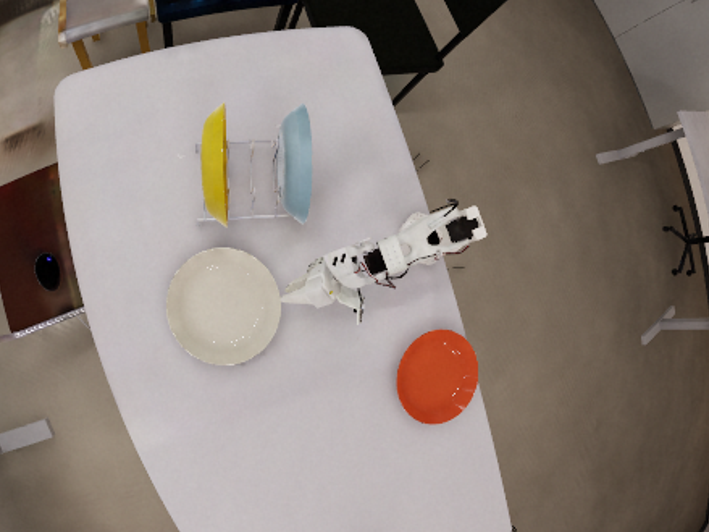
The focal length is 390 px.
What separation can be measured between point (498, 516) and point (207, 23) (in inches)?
81.63

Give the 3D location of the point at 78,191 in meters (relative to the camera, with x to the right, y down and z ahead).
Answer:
(-0.509, -0.139, 0.590)

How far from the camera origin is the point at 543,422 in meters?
1.801

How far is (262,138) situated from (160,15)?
2.313 feet

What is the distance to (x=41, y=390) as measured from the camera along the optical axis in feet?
3.488

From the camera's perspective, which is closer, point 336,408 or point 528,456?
point 336,408

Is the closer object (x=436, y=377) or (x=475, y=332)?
(x=436, y=377)

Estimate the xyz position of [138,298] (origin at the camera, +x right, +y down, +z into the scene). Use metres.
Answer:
(-0.381, 0.054, 0.616)

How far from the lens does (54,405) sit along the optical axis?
1.075m

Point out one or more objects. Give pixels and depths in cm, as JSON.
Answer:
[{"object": "black chair", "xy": [385, 12], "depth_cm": 119.5}, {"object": "cream plate", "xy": [225, 295], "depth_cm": 66.8}, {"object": "yellow plate", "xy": [207, 156], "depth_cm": 49.8}, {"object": "blue plate", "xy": [294, 193], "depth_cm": 56.6}, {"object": "orange plate", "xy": [438, 358], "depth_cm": 79.9}]

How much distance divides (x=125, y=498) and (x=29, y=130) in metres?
1.469

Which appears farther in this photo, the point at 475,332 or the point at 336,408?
the point at 475,332

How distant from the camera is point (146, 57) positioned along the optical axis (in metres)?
0.650

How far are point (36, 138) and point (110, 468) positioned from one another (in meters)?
1.287

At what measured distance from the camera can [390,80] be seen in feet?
5.520

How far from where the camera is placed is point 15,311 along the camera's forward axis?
734 millimetres

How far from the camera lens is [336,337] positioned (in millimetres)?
733

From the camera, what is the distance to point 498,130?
1.880 m
